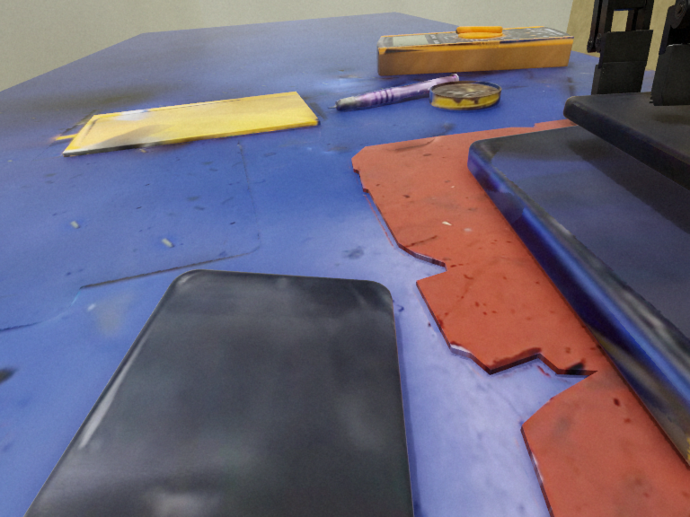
What depth would a depth sensor at the camera report for the yellow packet at <148, 134>? (in cm) Answer: 29 centimetres.
the point at <362, 321> vs the round shallow tin at <469, 94>, which is further away Answer: The round shallow tin at <469, 94>.
What is the range offset of the point at <619, 65> behind the point at <582, 380>? (in cm) Answer: 8 centimetres.
Please estimate how far the yellow packet at <148, 134> lies from the round shallow tin at <469, 94>. (in cm) Answer: 23 centimetres.
Now determine: the point at <489, 342> or the point at <648, 96>, which is farther from the camera? Answer: The point at <648, 96>.
